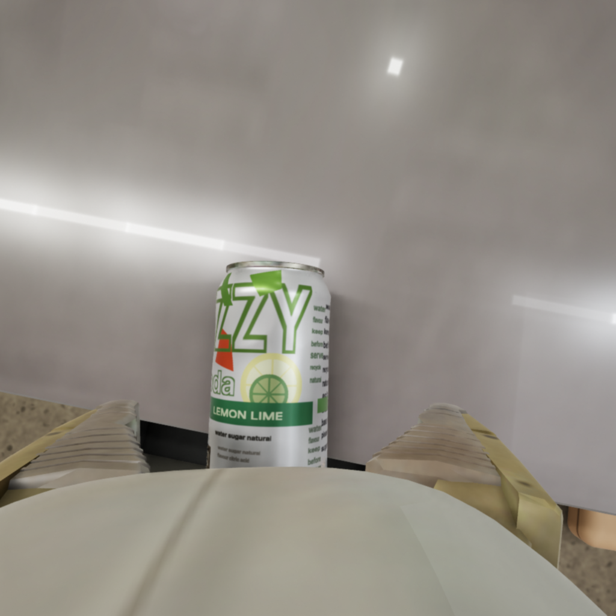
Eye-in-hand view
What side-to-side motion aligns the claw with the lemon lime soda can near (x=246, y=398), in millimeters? 19 mm left
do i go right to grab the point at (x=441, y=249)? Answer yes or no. yes
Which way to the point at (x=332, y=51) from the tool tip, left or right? right
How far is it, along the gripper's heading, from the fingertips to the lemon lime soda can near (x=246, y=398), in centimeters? 2.3 cm
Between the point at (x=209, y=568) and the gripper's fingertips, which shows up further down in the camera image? the point at (x=209, y=568)
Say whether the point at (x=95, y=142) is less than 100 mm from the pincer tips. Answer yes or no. no
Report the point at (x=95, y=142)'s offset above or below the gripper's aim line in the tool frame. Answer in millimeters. 146 mm up
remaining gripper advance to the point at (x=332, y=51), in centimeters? 13.4 cm
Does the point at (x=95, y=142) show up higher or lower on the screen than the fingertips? higher
